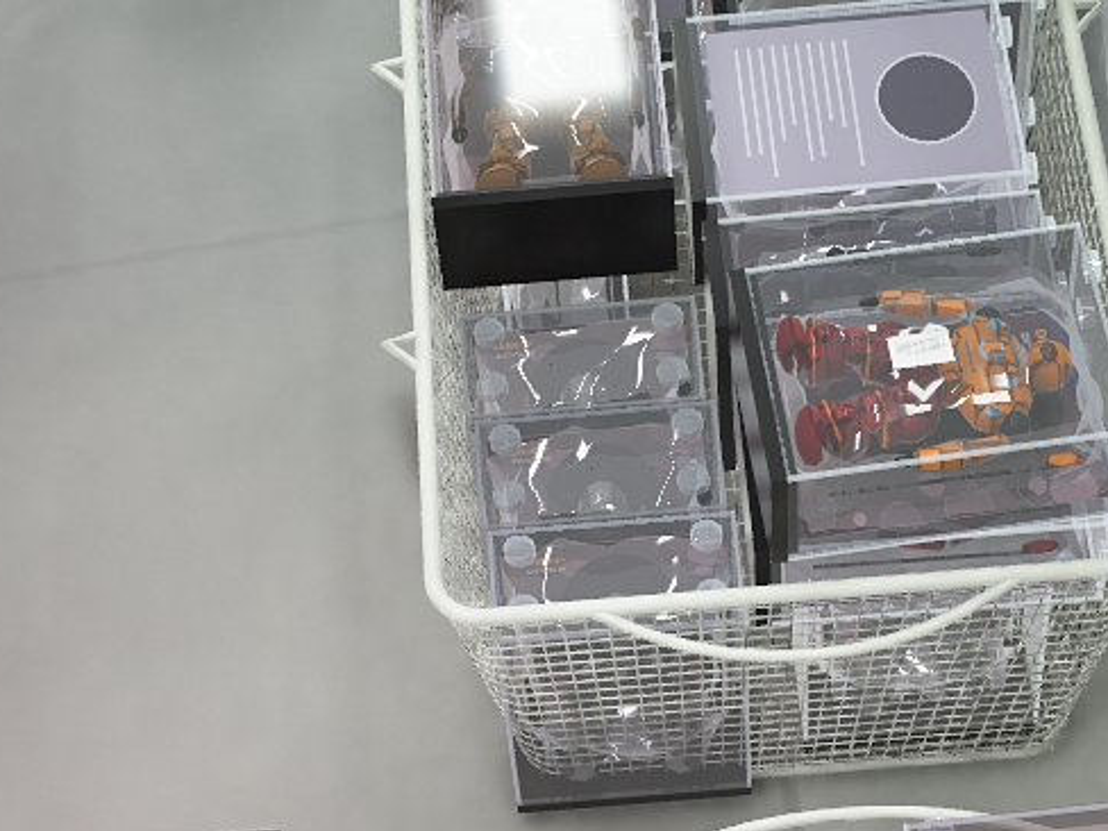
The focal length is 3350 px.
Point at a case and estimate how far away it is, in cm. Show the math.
Position in the image: (539, 187)
Opposite edges: (429, 145), (667, 131)
Apparent span = sqrt((667 - 429)**2 + (145 - 131)**2) = 238 px
Physical span ~ 8.4 cm
Depth = focal length * physical span / apparent span = 3350 * 8.4 / 238 = 118.2 cm
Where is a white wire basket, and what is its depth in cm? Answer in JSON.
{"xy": [421, 289], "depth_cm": 115.3}
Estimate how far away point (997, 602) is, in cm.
109.1
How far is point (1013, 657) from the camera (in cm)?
113.1
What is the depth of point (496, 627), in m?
1.085
